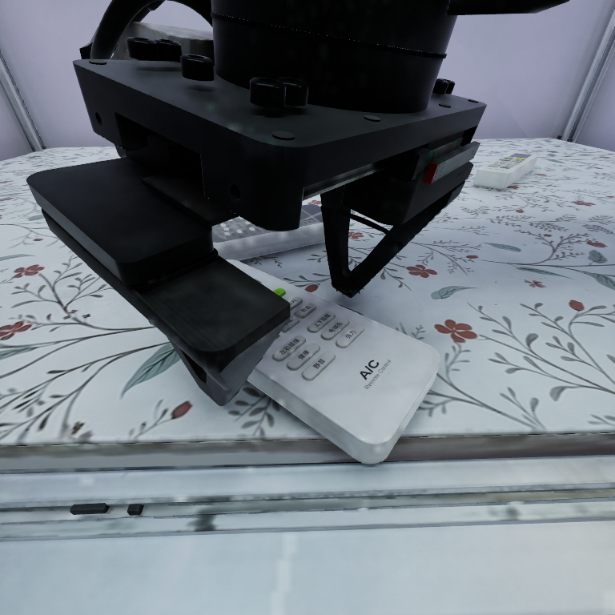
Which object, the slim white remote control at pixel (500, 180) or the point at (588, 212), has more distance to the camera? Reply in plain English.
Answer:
It would be the slim white remote control at pixel (500, 180).
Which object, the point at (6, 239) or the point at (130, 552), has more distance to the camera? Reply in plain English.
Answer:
It would be the point at (6, 239).
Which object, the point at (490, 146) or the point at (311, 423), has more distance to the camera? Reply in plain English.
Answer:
It would be the point at (490, 146).
